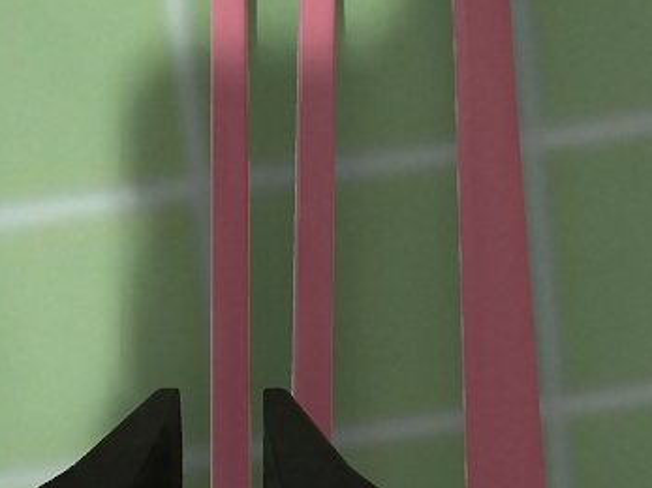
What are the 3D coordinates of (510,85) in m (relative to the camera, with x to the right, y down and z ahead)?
(0.027, -0.023, 0.140)

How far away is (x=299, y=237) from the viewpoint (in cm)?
13.8

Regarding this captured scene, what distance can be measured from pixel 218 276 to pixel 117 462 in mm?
51

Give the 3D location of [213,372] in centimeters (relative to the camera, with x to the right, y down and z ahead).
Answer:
(-1.7, 2.0, 13.9)

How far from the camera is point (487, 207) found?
142 millimetres

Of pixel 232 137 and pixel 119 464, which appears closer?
pixel 119 464

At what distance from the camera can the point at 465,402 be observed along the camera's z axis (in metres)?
0.15

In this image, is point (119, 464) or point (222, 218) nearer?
point (119, 464)

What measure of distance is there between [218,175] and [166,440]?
0.05 m

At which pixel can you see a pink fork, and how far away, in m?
(491, 218), 0.142 m

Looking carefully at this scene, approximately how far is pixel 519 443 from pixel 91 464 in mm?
79

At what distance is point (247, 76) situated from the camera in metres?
0.14

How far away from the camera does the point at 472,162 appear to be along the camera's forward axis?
0.462 feet

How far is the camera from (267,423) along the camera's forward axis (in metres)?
0.10

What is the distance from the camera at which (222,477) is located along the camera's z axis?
141mm

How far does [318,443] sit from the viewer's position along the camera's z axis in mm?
97
